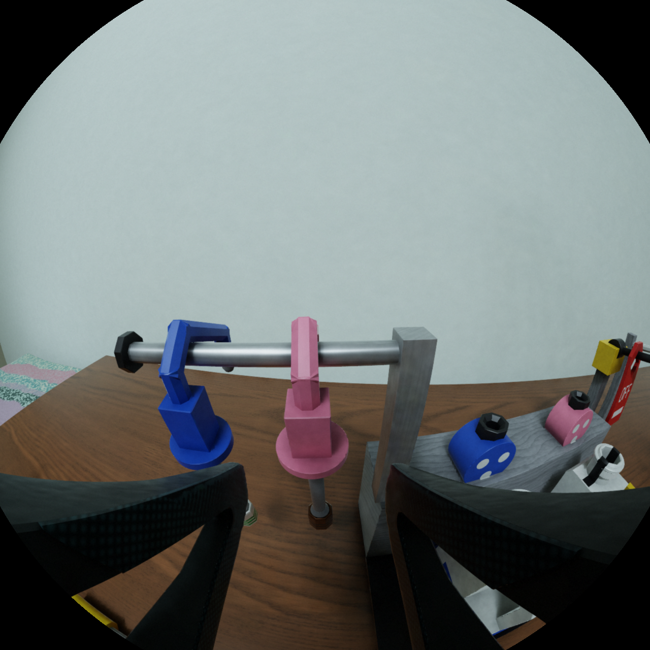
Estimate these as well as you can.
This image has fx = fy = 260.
Query: Depth-wise, point (334, 613) or point (581, 298): which comes first? Answer in JSON.
Result: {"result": "point (334, 613)"}
Query: Which is nearest the camera out of point (423, 353) and point (457, 225)? Answer in JSON.
Result: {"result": "point (423, 353)"}
Query: How far away from the viewer does point (537, 328) sit? Use centimeters. Answer in JSON.
Result: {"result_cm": 34.9}
